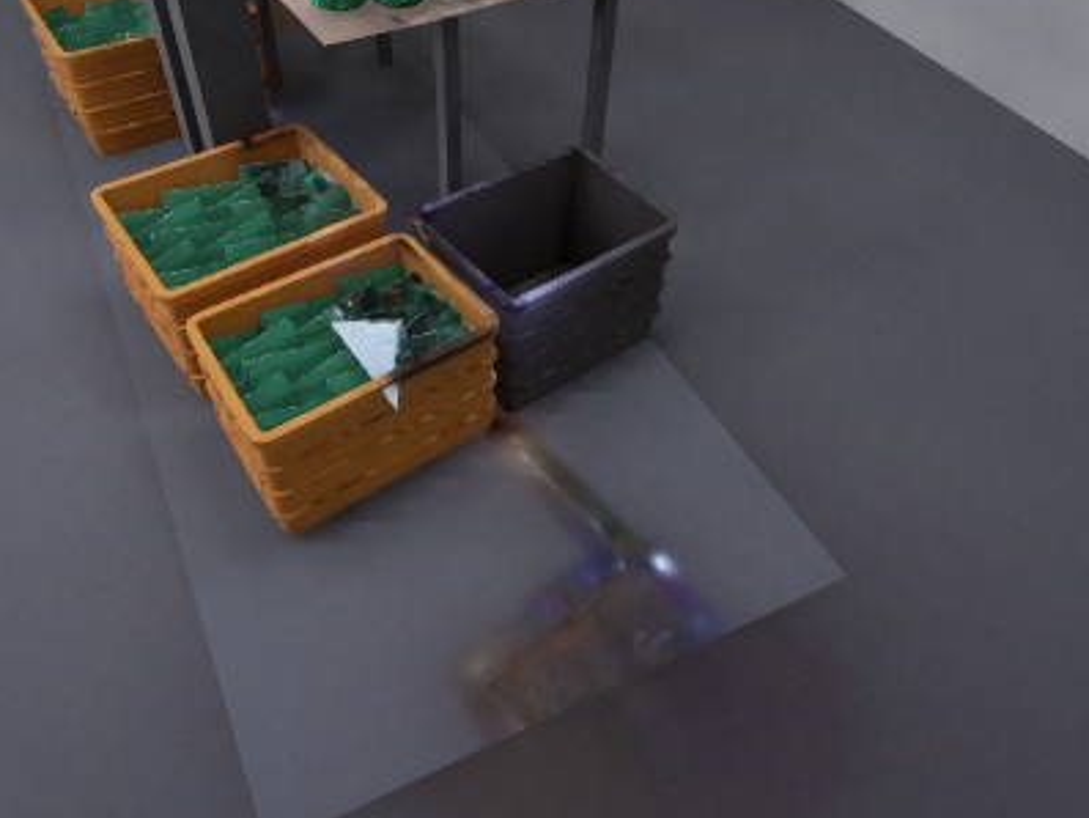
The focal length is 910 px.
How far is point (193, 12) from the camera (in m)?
1.89
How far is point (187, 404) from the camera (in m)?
1.94
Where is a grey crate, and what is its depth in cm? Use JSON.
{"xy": [577, 259], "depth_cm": 225.4}
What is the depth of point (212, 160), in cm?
205.1
